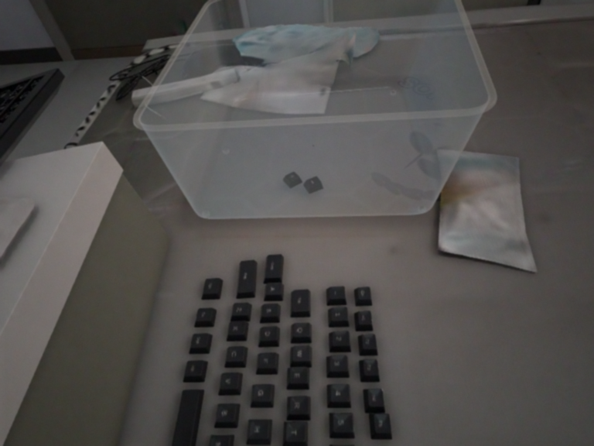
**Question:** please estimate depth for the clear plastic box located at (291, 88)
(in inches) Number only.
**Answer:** 22.2

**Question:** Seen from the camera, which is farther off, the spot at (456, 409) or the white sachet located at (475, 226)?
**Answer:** white sachet located at (475, 226)

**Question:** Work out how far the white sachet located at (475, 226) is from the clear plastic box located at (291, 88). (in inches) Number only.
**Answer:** 13.0

